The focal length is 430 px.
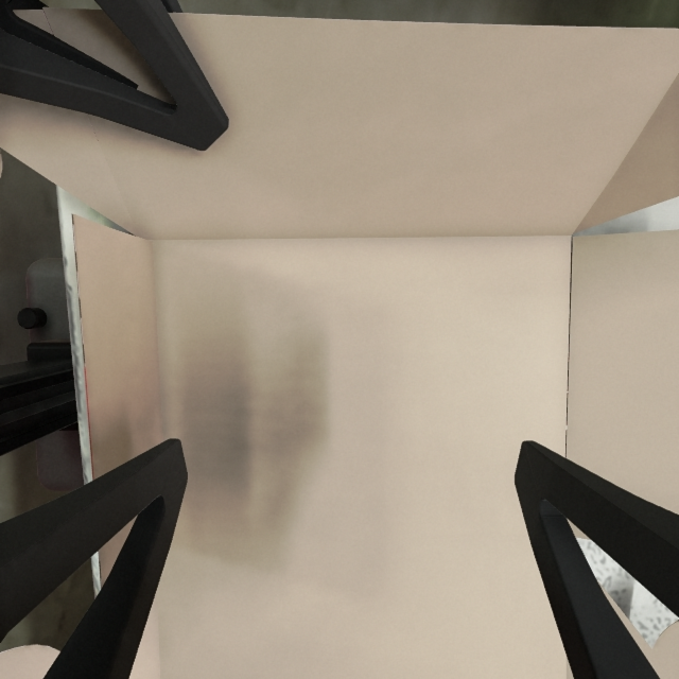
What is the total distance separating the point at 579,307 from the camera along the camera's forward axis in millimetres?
183

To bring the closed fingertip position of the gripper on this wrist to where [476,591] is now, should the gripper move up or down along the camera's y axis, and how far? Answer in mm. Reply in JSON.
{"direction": "down", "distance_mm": 79}

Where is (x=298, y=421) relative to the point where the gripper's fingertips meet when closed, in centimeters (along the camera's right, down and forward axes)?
(-2.0, 0.4, 7.0)

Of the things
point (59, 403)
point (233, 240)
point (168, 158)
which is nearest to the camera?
point (168, 158)

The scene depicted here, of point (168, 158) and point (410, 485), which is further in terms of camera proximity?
point (410, 485)

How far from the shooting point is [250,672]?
19.1 centimetres

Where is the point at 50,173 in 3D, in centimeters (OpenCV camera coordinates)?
(-10.4, -6.0, 15.6)

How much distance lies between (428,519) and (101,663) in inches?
5.42

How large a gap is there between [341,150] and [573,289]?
0.113m

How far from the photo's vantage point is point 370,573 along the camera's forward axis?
0.627ft

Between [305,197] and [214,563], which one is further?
[214,563]

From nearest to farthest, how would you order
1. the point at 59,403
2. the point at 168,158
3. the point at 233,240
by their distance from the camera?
the point at 168,158 → the point at 233,240 → the point at 59,403

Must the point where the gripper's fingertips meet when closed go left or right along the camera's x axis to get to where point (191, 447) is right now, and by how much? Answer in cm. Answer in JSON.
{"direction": "left", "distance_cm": 6.6}

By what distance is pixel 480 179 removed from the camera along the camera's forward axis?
15.6cm

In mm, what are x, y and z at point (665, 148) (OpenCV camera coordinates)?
(106, -62, 141)

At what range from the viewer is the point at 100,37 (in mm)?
124

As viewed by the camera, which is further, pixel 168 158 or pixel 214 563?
pixel 214 563

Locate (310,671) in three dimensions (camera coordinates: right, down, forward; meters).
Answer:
(-0.013, 0.146, 0.191)

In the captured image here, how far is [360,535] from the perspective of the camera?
0.191m

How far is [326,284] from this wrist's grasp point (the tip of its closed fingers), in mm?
86

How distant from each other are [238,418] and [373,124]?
0.411 feet

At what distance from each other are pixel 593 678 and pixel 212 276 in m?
0.168

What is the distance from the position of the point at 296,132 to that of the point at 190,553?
0.176 m

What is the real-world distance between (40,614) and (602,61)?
149.6cm

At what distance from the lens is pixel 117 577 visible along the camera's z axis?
9.4 centimetres

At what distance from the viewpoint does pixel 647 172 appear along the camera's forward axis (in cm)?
15.0

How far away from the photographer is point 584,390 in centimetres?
18.5
